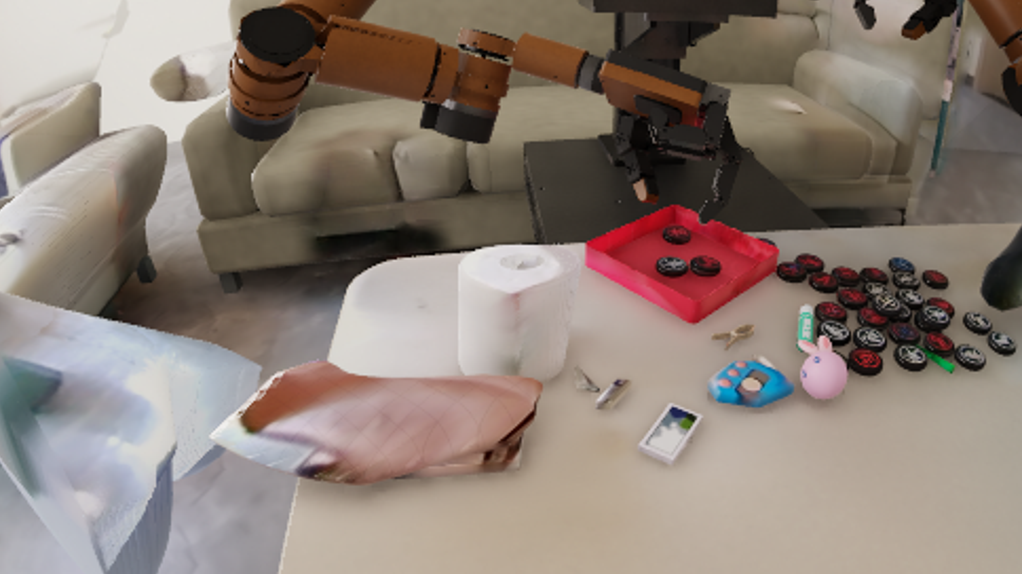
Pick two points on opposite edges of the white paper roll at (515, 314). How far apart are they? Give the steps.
Actual span ~ 11.3 cm
Edge pixels: (458, 314), (571, 314)
Span in the image = 571 - 458 = 113 px
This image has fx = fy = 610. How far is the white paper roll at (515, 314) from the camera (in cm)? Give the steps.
Distance from the camera = focal length * actual span / span in the image = 610 * 11.3 / 113 = 61.0 cm
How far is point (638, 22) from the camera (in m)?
1.019
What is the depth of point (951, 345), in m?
0.640
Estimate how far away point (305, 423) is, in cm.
52.1
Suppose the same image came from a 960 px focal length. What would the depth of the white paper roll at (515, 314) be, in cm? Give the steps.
Distance from the camera = focal length * actual span / span in the image = 960 * 11.3 / 113 = 96.0 cm
